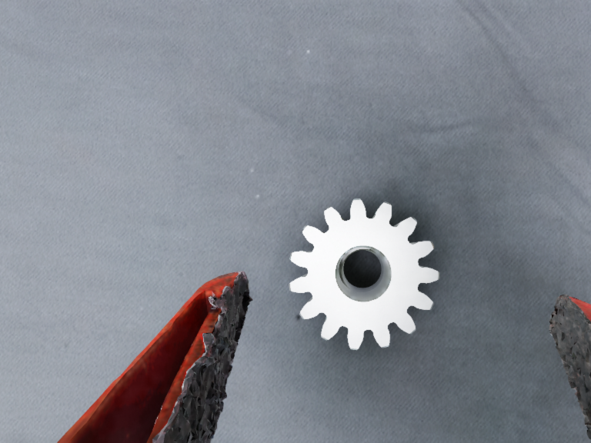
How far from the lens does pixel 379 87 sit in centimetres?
17.6

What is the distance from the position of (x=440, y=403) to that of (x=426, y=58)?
0.447 feet

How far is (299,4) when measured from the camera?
183 mm

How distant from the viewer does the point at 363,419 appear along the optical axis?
0.169m

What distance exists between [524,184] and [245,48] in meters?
0.126

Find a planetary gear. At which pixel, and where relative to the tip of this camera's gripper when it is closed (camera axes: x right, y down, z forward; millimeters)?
(354, 230), offset (-8, -18, 19)

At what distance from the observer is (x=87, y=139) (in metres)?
0.190

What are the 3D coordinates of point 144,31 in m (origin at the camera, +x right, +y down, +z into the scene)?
(-0.063, -0.079, 0.190)

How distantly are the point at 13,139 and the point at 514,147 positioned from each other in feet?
0.674

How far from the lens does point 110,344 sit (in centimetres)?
18.3

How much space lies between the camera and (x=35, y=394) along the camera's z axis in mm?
186

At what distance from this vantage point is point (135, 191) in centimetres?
18.6

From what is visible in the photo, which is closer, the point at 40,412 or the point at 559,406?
the point at 559,406

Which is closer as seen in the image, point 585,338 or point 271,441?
point 585,338

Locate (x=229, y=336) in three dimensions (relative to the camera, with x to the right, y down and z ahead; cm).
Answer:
(-1.3, 2.3, 9.0)

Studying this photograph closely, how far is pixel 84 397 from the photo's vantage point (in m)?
0.183

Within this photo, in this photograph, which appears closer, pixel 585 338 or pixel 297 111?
pixel 585 338

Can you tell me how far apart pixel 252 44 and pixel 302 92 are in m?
0.029
